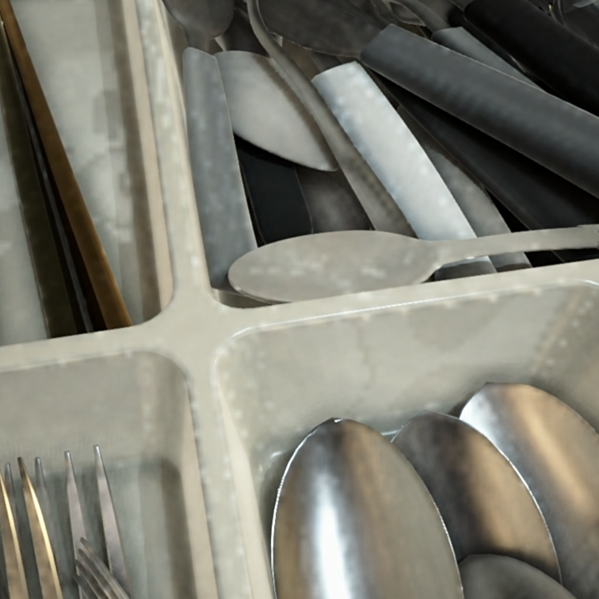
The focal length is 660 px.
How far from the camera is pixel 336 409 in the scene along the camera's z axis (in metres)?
0.156

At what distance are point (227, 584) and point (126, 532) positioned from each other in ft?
0.174

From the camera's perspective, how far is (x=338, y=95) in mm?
208

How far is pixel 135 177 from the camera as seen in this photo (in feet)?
0.704

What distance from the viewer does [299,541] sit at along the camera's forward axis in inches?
5.34

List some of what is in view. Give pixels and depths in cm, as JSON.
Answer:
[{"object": "dark grey utensil", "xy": [506, 108], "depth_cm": 18.9}, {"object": "chopstick", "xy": [32, 207], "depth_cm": 19.4}]

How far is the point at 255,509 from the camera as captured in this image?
14.0cm

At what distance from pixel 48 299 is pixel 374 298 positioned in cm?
9.0

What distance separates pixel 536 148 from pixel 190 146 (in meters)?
0.095

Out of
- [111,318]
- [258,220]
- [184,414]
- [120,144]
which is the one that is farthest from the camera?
[120,144]

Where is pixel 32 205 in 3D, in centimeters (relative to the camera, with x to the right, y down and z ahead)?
(-7.8, -2.7, 19.5)

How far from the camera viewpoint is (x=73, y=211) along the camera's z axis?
0.639ft

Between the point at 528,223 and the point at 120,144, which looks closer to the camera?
the point at 528,223

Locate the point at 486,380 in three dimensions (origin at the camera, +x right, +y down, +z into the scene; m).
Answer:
(0.046, 0.020, 0.162)

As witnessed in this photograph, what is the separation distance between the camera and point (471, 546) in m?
0.141

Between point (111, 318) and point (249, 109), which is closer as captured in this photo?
point (111, 318)

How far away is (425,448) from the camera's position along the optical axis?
0.145m
